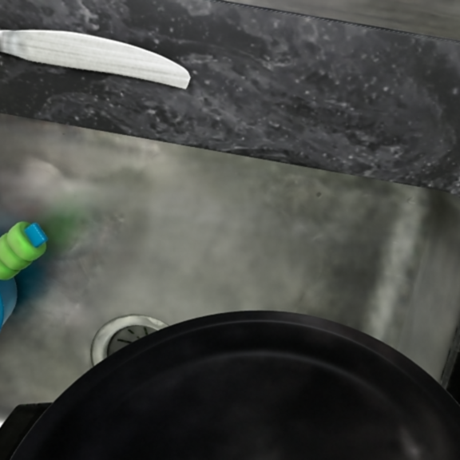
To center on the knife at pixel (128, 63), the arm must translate left.
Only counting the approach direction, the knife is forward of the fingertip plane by 20.7 centimetres.
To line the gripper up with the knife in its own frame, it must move 7.5 centimetres up.
